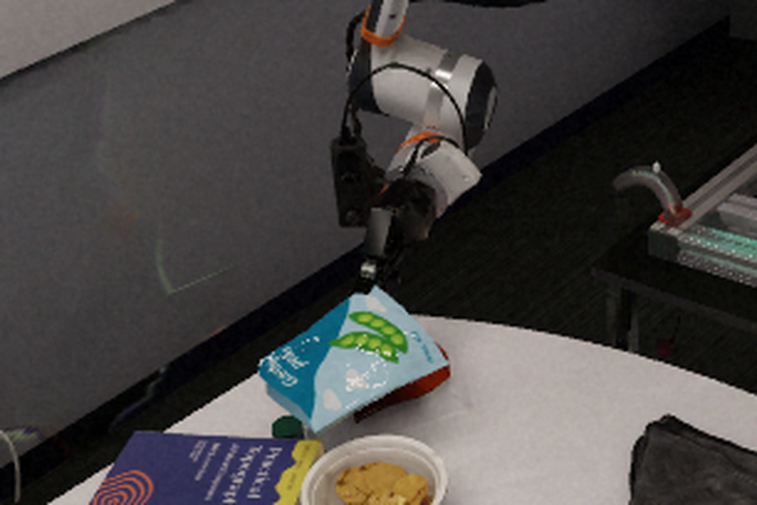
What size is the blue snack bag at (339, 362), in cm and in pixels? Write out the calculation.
Physical span ≈ 18.4 cm
Edges: (272, 400), (415, 321)
Span in the image = √((415 − 272)² + (400 − 321)²) = 163 px
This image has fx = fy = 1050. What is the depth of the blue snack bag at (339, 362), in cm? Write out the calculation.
Depth = focal length × physical span ÷ span in the image = 1050 × 18.4 ÷ 163 = 118.5 cm
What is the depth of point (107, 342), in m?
2.52
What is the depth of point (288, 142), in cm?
264.6
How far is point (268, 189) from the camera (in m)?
2.66
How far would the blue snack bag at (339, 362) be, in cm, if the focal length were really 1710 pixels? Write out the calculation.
Depth = focal length × physical span ÷ span in the image = 1710 × 18.4 ÷ 163 = 193.0 cm
